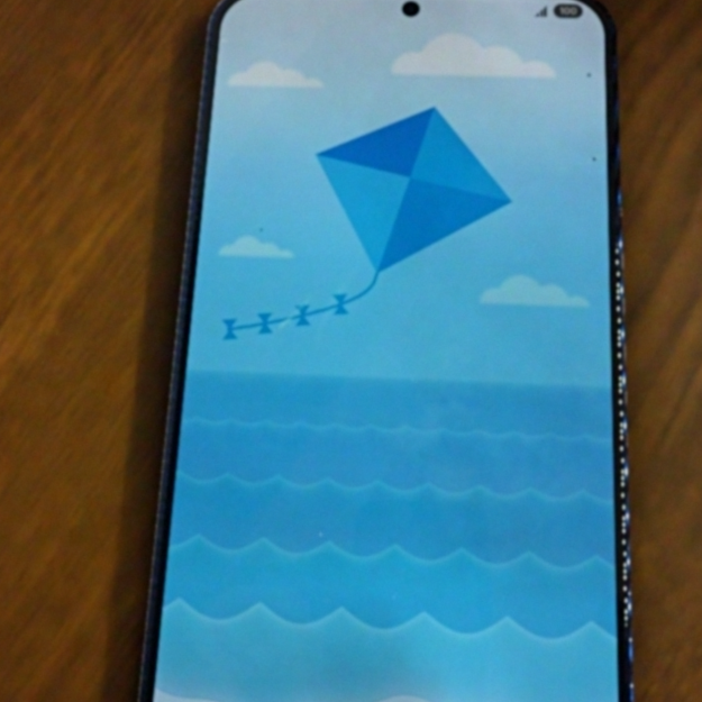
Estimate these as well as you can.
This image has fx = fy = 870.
> Am I right that pixel (127, 174) is closer to the camera than pixel (447, 649), or not? Answer yes or no.
No.
> In three-dimensional space, how far apart are pixel (127, 174) and pixel (354, 412)? Tell me briefly.
Roughly 0.064 meters in a straight line.
> What depth would a depth sensor at the camera report for pixel (313, 361)? Tell me briefly.
I'd say 0.145 meters.
> In this picture, how far from the camera is pixel (354, 412)? Tell me briefly.
Close to 0.142 meters.
> What's the range from the camera to pixel (613, 225)? Tell me briefly.
I'd estimate 0.148 meters.
> What's the z-distance of pixel (392, 499) from the camera? Tell me briefly.
Looks like 0.139 meters.
